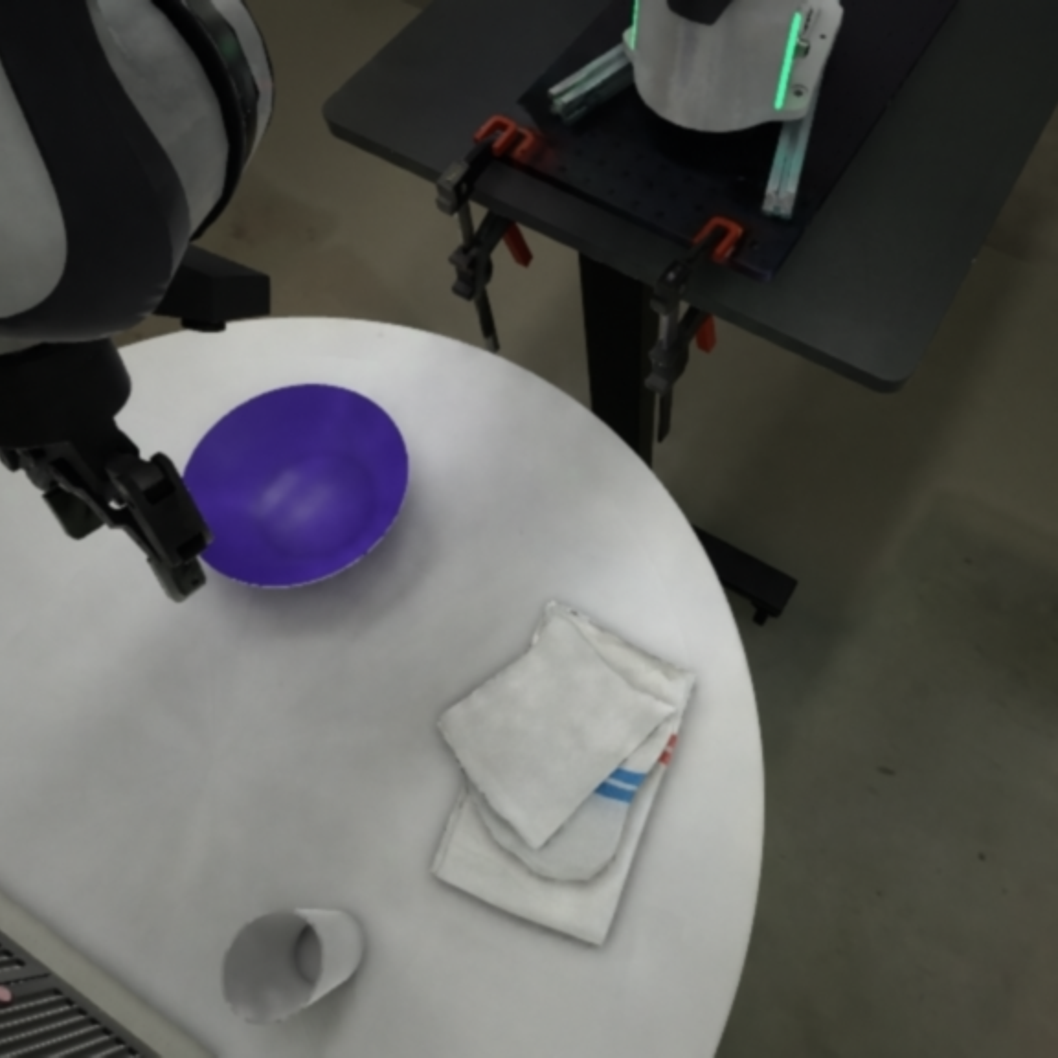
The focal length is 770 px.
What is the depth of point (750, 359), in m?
1.691
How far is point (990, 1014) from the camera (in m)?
1.206
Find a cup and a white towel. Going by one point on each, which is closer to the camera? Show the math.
Cup: at (272, 967), depth ≈ 55.1 cm
White towel: at (586, 735), depth ≈ 62.6 cm
Depths: 55.1 < 62.6
Closer: cup
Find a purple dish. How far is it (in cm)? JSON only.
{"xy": [281, 493], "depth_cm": 73.6}
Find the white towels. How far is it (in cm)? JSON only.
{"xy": [553, 899], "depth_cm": 59.0}
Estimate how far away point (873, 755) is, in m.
1.360
